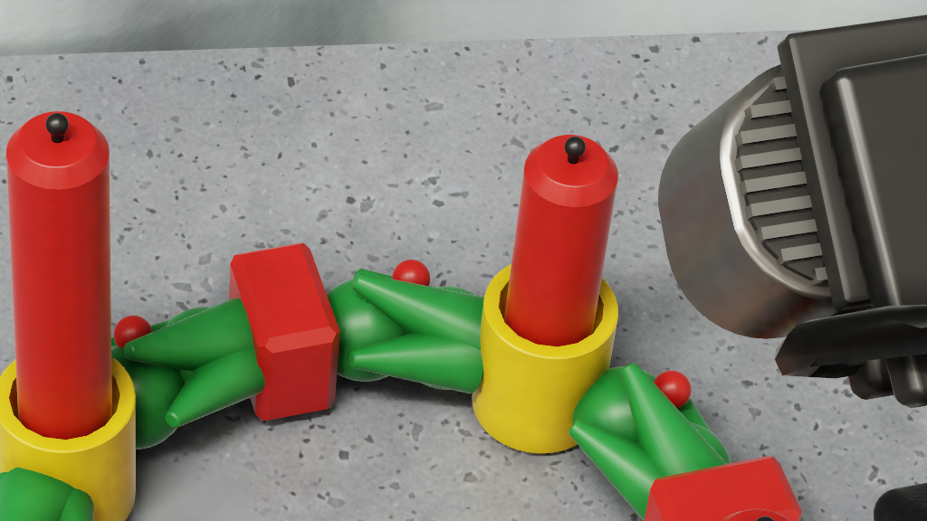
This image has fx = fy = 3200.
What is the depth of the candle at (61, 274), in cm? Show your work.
Physical size ≈ 1.6 cm
Endpoints: (11, 276), (110, 274)
Apparent size = √((110 − 11)² + (276 − 274)²) = 99 px
Distance from the camera = focal length × physical size / apparent size = 3200 × 1.6 / 99 = 51.7 cm
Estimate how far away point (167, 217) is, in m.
0.61
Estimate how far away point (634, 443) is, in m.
0.56
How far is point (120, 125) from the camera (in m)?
0.63
